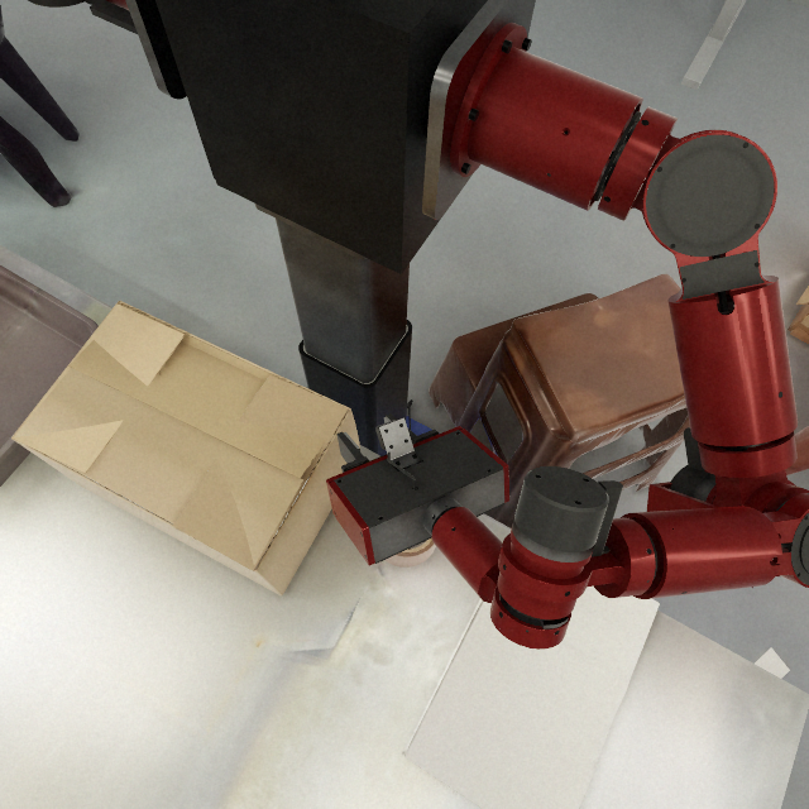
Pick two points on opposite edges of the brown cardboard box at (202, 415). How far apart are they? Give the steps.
Real size: about 25.1 cm
Opposite edges: (145, 521), (236, 355)
Size in the image = sqrt((236 - 145)^2 + (521 - 355)^2) = 189 px
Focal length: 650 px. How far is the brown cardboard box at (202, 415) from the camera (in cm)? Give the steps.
Depth = focal length * real size / size in the image = 650 * 25.1 / 189 = 86.3 cm
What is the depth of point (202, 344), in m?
0.906
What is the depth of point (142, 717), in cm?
89.7
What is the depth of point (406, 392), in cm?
146.1
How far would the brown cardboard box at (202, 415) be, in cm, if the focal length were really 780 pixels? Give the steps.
Depth = focal length * real size / size in the image = 780 * 25.1 / 189 = 103.6 cm
